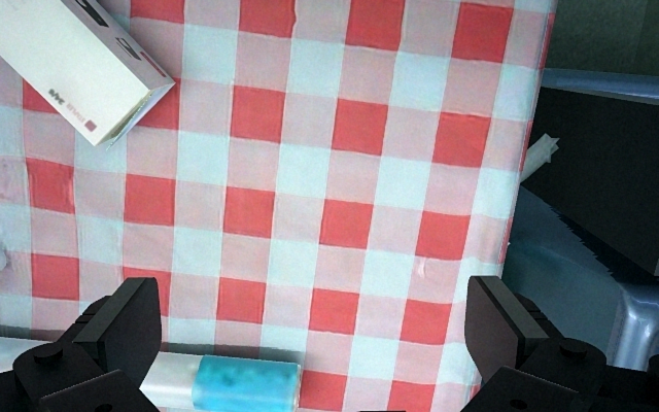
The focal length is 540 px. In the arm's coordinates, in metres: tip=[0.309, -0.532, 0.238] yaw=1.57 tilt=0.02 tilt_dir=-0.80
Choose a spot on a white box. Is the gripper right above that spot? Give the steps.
White box: pixel (59, 40)
Going straight down, the gripper lands at: (320, 141)
Offset right in the image ≈ -0.168 m
Offset up in the image ≈ 0.075 m
Image right, in the arm's axes = (cos(yaw), sin(yaw)) = (cos(1.57), sin(1.57)) = (0.001, 1.000)
Image up, in the arm's axes = (-sin(yaw), cos(yaw)) = (-1.000, 0.001)
Move = offset right · image right + offset up · image up = -0.168 · (0.001, 1.000) + 0.075 · (-1.000, 0.001) = (-0.075, -0.168) m
New position = tip + move = (0.309, -0.532) + (-0.075, -0.168) = (0.234, -0.700) m
Distance to move = √((-0.075)² + (-0.168)²) = 0.184 m
Lined up (within 0.02 m)? 0.184 ≥ 0.02, so no
